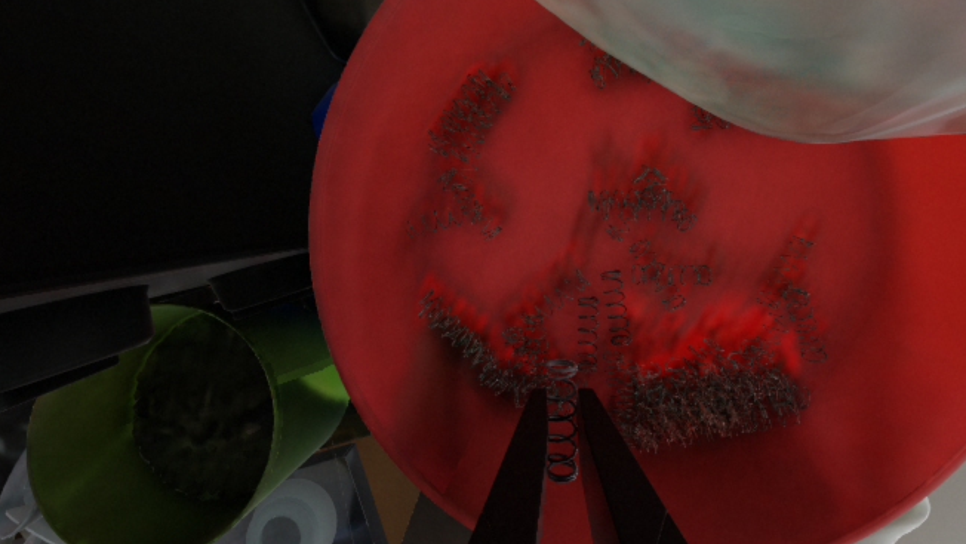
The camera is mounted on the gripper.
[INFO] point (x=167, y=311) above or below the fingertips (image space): above
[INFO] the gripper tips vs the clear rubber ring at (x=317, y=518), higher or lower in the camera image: higher
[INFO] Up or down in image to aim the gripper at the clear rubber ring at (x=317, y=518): down
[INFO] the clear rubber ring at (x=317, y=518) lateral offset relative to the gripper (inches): left 5.2
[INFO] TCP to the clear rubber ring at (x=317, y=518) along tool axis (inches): 1.3
